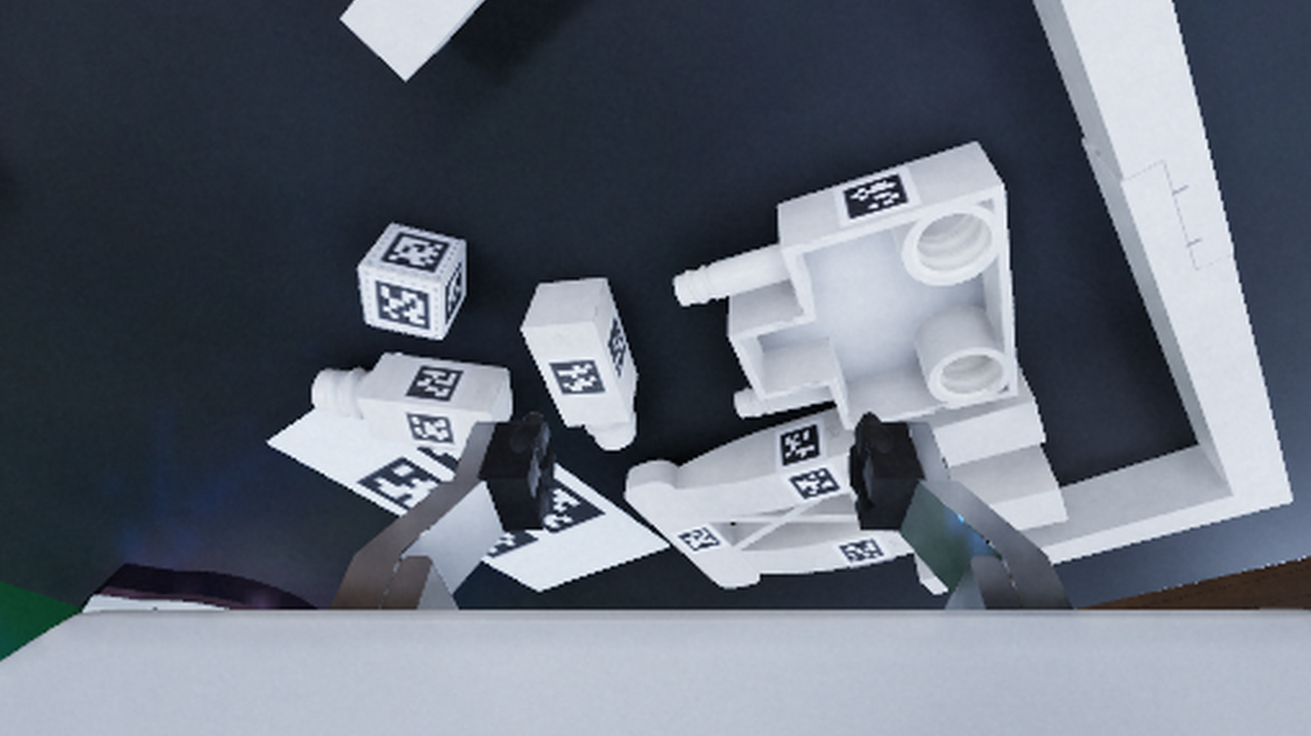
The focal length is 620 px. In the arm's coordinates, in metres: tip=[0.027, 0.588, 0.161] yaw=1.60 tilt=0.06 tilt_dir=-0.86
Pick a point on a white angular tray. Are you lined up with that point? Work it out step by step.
White angular tray: pixel (920, 315)
Where the gripper would land: (718, 174)
Gap right in the image ≈ 0.085 m
Gap up in the image ≈ -0.059 m
Image right, in the arm's axes = (cos(yaw), sin(yaw)) = (cos(1.60), sin(1.60)) = (-0.029, 1.000)
Image up, in the arm's axes = (-sin(yaw), cos(yaw)) = (-1.000, -0.029)
Move = gap right × image right + gap up × image up = 0.085 × (-0.029, 1.000) + (-0.059) × (-1.000, -0.029) = (0.057, 0.087) m
New position = tip + move = (0.027, 0.588) + (0.057, 0.087) = (0.084, 0.675) m
Length of the move = √(0.057² + 0.087²) = 0.104 m
Lined up (within 0.02 m)? 0.104 ≥ 0.02, so no
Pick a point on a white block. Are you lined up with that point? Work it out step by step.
White block: pixel (585, 377)
Where the gripper would land: (718, 174)
Gap right in the image ≈ -0.053 m
Gap up in the image ≈ -0.076 m
Image right, in the arm's axes = (cos(yaw), sin(yaw)) = (cos(1.60), sin(1.60)) = (-0.029, 1.000)
Image up, in the arm's axes = (-sin(yaw), cos(yaw)) = (-1.000, -0.029)
Move = gap right × image right + gap up × image up = -0.053 × (-0.029, 1.000) + (-0.076) × (-1.000, -0.029) = (0.078, -0.051) m
New position = tip + move = (0.027, 0.588) + (0.078, -0.051) = (0.105, 0.537) m
Length of the move = √(0.078² + (-0.051)²) = 0.093 m
Lined up (within 0.02 m)? 0.093 ≥ 0.02, so no
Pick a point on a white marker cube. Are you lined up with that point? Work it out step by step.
White marker cube: pixel (428, 284)
Where the gripper would land: (718, 174)
Gap right in the image ≈ -0.106 m
Gap up in the image ≈ -0.030 m
Image right, in the arm's axes = (cos(yaw), sin(yaw)) = (cos(1.60), sin(1.60)) = (-0.029, 1.000)
Image up, in the arm's axes = (-sin(yaw), cos(yaw)) = (-1.000, -0.029)
Move = gap right × image right + gap up × image up = -0.106 × (-0.029, 1.000) + (-0.030) × (-1.000, -0.029) = (0.033, -0.105) m
New position = tip + move = (0.027, 0.588) + (0.033, -0.105) = (0.060, 0.483) m
Length of the move = √(0.033² + (-0.105)²) = 0.110 m
Lined up (within 0.02 m)? 0.110 ≥ 0.02, so no
